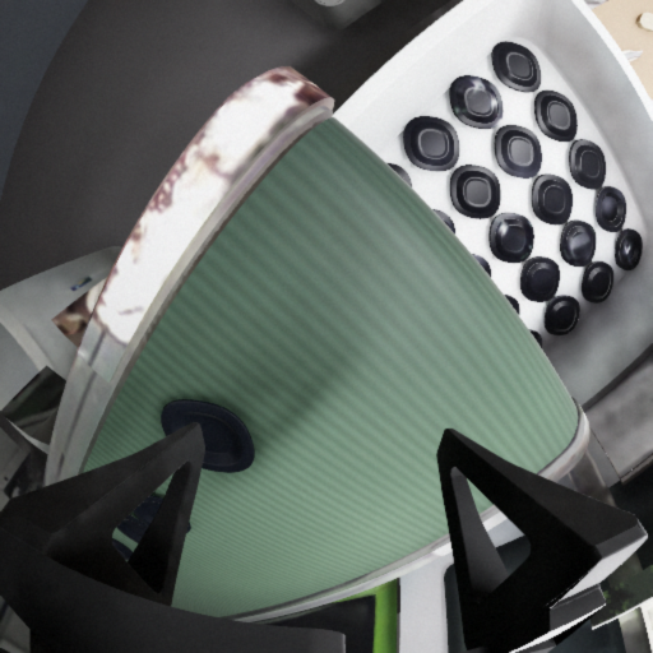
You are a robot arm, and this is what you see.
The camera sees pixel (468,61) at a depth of 0.238m.
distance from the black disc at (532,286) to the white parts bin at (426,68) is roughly 0.288m
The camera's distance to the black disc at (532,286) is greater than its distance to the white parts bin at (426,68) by 0.147m.
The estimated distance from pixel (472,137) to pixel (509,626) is 0.398m.
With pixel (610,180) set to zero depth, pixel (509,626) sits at -0.234m.
